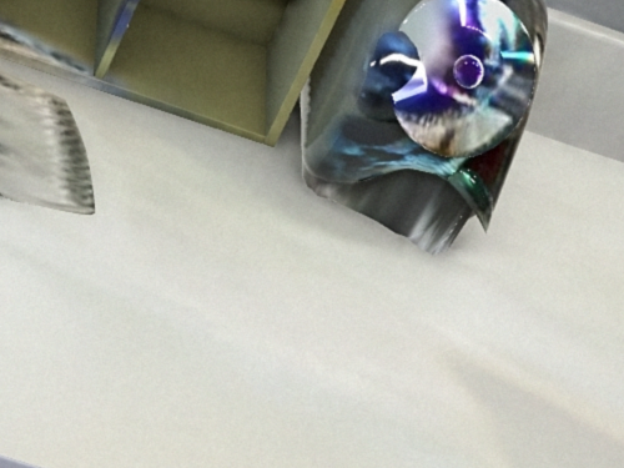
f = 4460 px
Q1. What's the camera's distance to the spot at pixel (157,436)? Measure in centimetres. Reply in plain English.
A1. Maybe 299cm.

Q2. What depth does the camera see the gray sheet located at (50,156) at? Measure in centimetres. Reply in plain English.
A2. Approximately 319cm.

Q3. Along the viewing direction, how far away is the spot at pixel (229,84)? Measure in centimetres. Reply in plain English.
A3. Looks like 335cm.

Q4. I'm wondering how far the spot at pixel (157,436) is from the gray sheet located at (50,156). Measure in centimetres. Reply in plain English.
A4. It's about 29cm.

